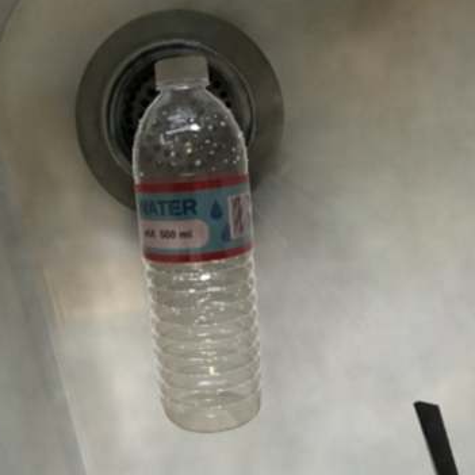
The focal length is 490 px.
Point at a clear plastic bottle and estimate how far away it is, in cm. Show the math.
Pixel: (215, 283)
Endpoints: (183, 80), (212, 432)
Span in pixels = sqrt((212 - 183)^2 + (432 - 80)^2) = 353 px
Real span: about 18.4 cm
Distance from the camera = focal length * real span / span in pixels = 490 * 18.4 / 353 = 25.5 cm
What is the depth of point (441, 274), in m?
0.298
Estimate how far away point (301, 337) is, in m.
0.311
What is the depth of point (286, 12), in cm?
26.8
